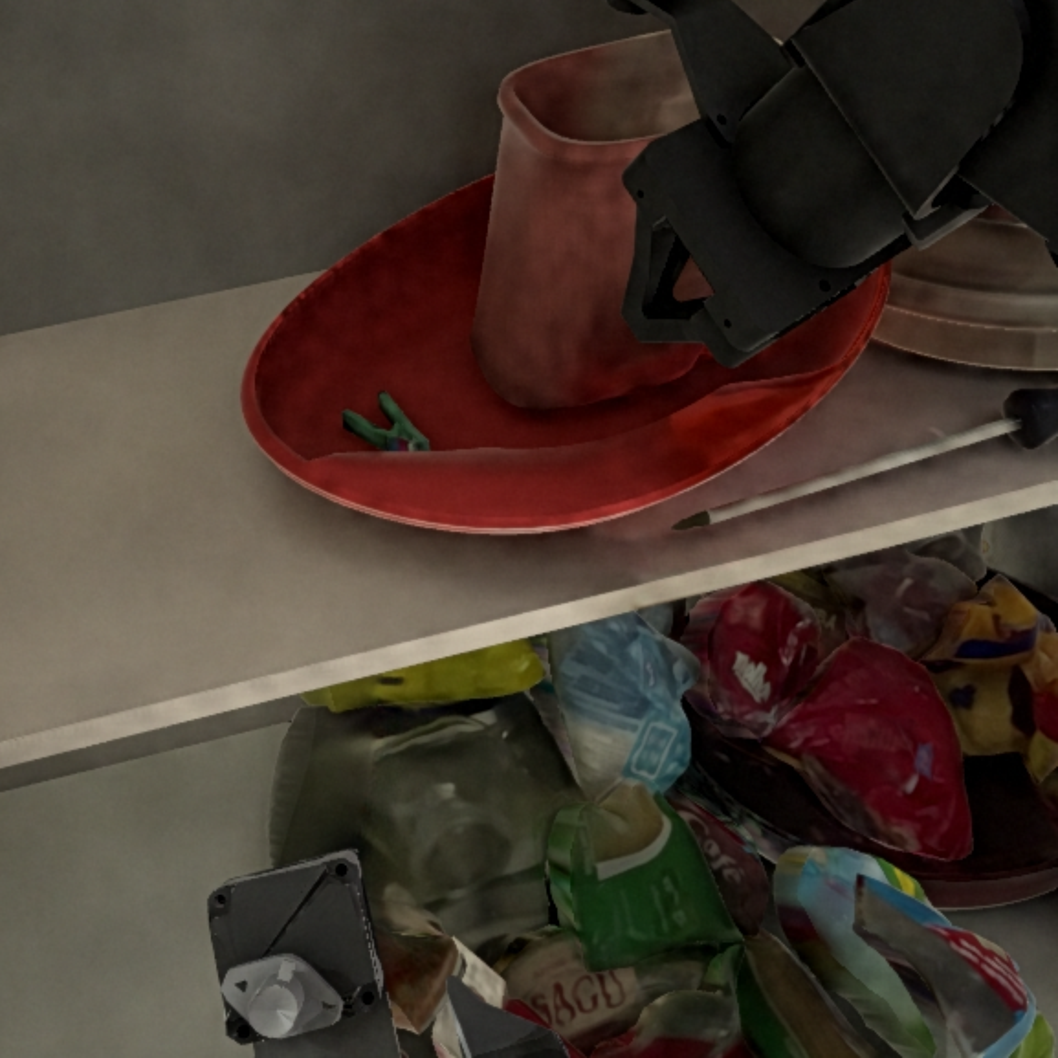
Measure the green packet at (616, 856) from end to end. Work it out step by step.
Real size ≈ 9.4 cm
Opposite edges: (591, 801), (661, 953)
Size in the image = √((661 − 591)² + (953 − 801)²) = 167 px
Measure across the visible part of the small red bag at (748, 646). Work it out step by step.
Real size ≈ 10.6 cm
Opposite edges: (698, 714), (789, 592)
Size in the image = √((789 − 698)² + (714 − 592)²) = 152 px
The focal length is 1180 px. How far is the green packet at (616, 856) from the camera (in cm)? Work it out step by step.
Distance from the camera = focal length × real size ÷ size in the image = 1180 × 9.4 ÷ 167 = 66.4 cm
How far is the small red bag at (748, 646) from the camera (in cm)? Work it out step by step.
Distance from the camera = focal length × real size ÷ size in the image = 1180 × 10.6 ÷ 152 = 82.3 cm
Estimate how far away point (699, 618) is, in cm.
83.3
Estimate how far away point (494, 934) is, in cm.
74.1
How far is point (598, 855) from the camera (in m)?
0.69
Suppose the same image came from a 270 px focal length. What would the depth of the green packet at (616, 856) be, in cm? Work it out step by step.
Distance from the camera = focal length × real size ÷ size in the image = 270 × 9.4 ÷ 167 = 15.2 cm
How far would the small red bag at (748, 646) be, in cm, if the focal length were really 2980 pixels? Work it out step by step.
Distance from the camera = focal length × real size ÷ size in the image = 2980 × 10.6 ÷ 152 = 207.8 cm
